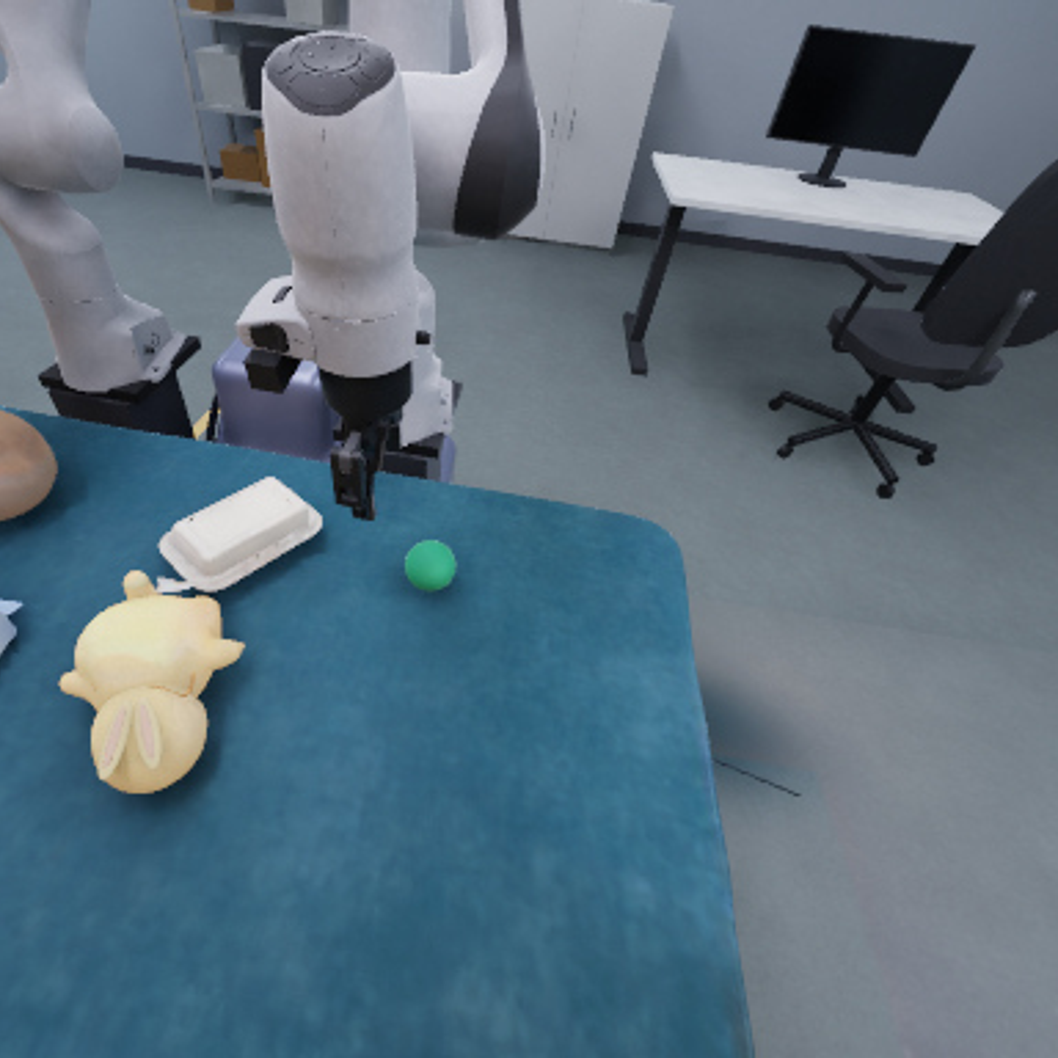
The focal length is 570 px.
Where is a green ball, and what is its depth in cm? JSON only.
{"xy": [431, 555], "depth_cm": 67.7}
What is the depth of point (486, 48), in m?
0.39
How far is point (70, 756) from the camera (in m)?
0.54
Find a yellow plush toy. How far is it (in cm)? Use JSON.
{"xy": [147, 748], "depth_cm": 46.8}
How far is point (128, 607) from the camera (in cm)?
54.7
